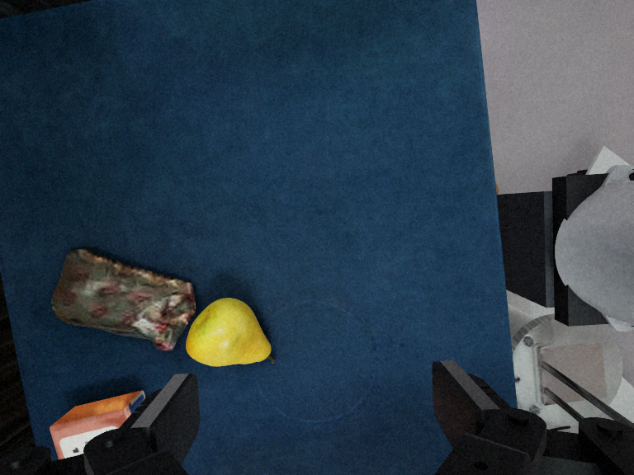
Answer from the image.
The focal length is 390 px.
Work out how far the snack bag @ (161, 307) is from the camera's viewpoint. approx. 44.4 centimeters
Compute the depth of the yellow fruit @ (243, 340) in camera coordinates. approx. 40.9 centimeters
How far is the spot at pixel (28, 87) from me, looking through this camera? approx. 45.1 centimeters
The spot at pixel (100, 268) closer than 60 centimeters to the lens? yes
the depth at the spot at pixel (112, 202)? approx. 46.0 centimeters
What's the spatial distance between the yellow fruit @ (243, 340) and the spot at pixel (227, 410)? approx. 13.2 centimeters
